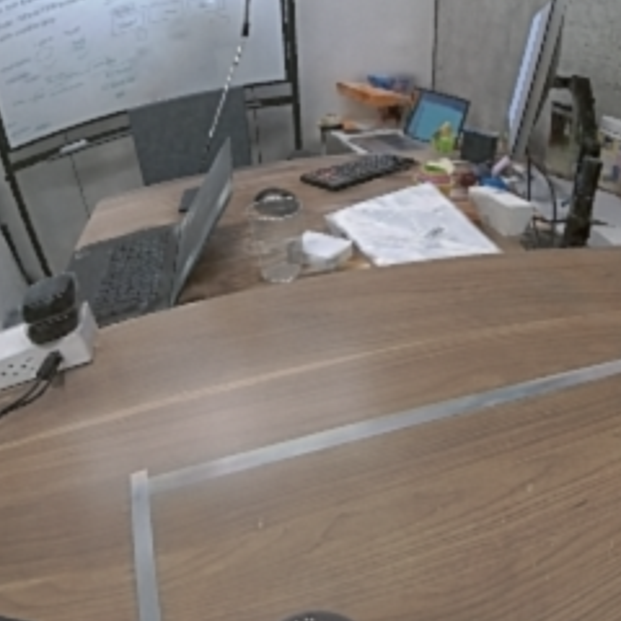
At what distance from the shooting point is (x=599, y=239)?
2.615 ft

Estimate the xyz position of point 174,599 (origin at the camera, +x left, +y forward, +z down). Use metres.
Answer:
(0.104, 0.282, 0.202)

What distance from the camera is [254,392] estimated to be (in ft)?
1.482

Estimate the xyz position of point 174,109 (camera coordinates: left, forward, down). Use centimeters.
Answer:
(48.6, 158.1, -75.8)

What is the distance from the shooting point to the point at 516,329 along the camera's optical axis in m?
0.512

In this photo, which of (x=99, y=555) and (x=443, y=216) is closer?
(x=99, y=555)

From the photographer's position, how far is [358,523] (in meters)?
0.325

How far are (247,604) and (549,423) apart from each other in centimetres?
31.8

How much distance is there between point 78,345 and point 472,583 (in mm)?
472

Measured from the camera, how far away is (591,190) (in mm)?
702

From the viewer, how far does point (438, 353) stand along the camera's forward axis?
48.2 centimetres

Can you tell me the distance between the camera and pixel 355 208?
0.852 meters

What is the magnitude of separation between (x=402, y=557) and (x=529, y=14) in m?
1.856

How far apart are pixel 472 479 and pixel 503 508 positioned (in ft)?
0.119

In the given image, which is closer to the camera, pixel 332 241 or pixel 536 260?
pixel 536 260

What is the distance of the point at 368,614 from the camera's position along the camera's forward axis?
265mm

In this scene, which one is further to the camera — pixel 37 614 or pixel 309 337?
pixel 309 337
